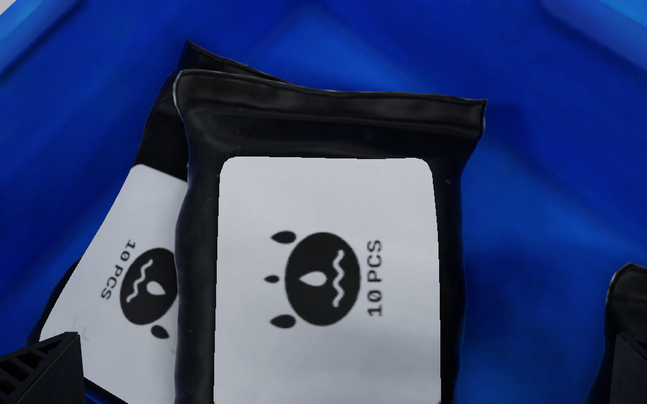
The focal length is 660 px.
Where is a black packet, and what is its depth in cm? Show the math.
Position in the image: (277, 216)
Edge pixels: (174, 236), (463, 236)
Size in the image = 463 − 174 = 289 px
Real size ≈ 7.5 cm
Depth = focal length × real size / size in the image = 660 × 7.5 / 289 = 17.1 cm
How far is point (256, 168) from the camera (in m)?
0.17
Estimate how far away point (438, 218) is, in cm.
16.8
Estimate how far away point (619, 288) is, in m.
0.17
